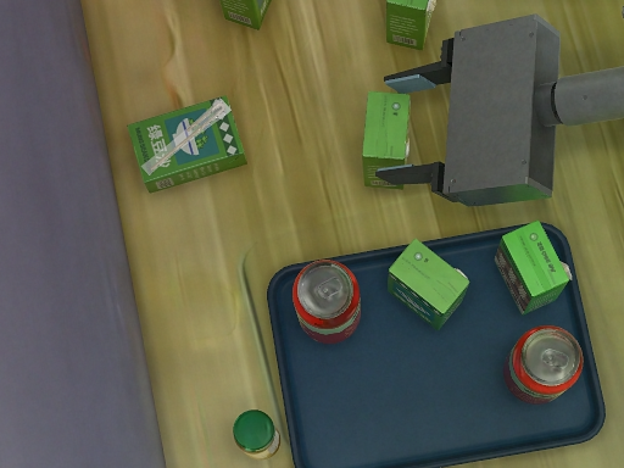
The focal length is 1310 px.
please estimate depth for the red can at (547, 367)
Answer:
approx. 1.14 meters
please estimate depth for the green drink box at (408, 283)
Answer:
approx. 1.17 meters
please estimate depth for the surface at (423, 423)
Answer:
approx. 1.24 meters
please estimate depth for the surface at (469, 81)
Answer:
approx. 1.14 meters
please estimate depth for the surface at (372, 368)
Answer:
approx. 1.25 meters
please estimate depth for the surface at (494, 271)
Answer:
approx. 1.27 meters
